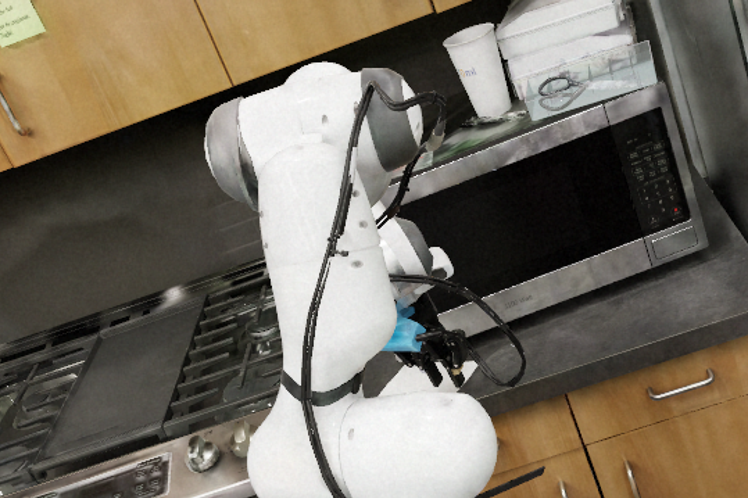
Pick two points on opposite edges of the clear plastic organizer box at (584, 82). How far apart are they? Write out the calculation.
True span ≈ 20.5 cm
Edge pixels: (524, 101), (653, 61)
Span in pixels = √((653 - 524)² + (101 - 61)²) = 135 px
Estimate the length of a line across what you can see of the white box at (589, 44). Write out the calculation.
True span ≈ 22.2 cm
Edge pixels: (510, 81), (634, 23)
Span in pixels = √((634 - 510)² + (81 - 23)²) = 137 px
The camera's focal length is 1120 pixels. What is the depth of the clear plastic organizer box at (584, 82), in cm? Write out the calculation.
Distance from the camera = focal length · true span / span in pixels = 1120 · 20.5 / 135 = 170.1 cm
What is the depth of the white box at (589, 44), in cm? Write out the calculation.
Distance from the camera = focal length · true span / span in pixels = 1120 · 22.2 / 137 = 181.5 cm
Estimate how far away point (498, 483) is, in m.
1.817
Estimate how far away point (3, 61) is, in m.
1.768
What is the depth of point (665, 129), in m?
1.723
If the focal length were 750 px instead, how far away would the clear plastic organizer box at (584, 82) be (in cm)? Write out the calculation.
Distance from the camera = focal length · true span / span in pixels = 750 · 20.5 / 135 = 113.9 cm
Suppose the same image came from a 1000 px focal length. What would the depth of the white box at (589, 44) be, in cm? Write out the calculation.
Distance from the camera = focal length · true span / span in pixels = 1000 · 22.2 / 137 = 162.0 cm
